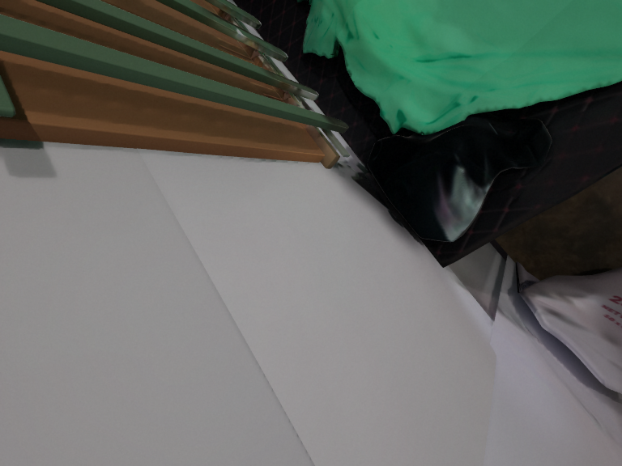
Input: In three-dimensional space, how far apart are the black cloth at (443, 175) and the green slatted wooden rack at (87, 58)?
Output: 54.2 cm
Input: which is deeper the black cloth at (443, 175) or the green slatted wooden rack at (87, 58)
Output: the black cloth
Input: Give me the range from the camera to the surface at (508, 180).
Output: 58.4 cm
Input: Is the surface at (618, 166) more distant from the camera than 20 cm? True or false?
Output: true
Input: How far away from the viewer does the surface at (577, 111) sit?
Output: 51.3 cm
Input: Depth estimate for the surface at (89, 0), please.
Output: 31.3 cm
